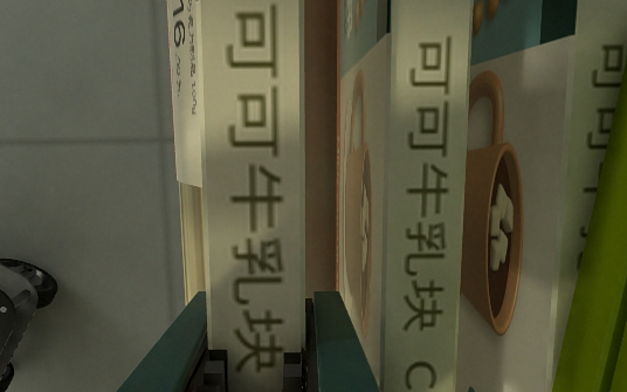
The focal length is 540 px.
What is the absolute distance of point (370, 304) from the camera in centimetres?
8.9

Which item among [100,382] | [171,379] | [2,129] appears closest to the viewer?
[171,379]

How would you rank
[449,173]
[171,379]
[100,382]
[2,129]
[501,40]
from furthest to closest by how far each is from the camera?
1. [100,382]
2. [2,129]
3. [501,40]
4. [449,173]
5. [171,379]

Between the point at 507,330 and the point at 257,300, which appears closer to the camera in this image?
the point at 257,300

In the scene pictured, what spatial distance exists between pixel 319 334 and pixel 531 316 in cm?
4.0

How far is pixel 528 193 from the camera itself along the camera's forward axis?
0.286ft

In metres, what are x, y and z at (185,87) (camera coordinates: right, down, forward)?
(-0.038, -0.032, 0.161)

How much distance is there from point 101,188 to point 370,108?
1.44m

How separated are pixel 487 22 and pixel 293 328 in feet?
0.24

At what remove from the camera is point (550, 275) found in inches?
3.16

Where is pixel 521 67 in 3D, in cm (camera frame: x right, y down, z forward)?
(3.4, -2.1, 9.0)

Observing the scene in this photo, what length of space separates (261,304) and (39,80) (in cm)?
150.2

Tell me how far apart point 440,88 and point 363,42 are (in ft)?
0.09

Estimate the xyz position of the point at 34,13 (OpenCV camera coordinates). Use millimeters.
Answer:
(-689, -449, 1344)

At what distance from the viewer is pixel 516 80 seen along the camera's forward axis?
0.09 m

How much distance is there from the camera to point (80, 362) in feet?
4.79

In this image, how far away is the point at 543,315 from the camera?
0.08 metres

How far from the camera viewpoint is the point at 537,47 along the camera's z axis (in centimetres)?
8.4

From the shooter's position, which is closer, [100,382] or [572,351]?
[572,351]

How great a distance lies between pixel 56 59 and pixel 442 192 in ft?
4.87

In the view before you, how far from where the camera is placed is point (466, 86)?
74mm

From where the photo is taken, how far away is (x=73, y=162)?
1394mm
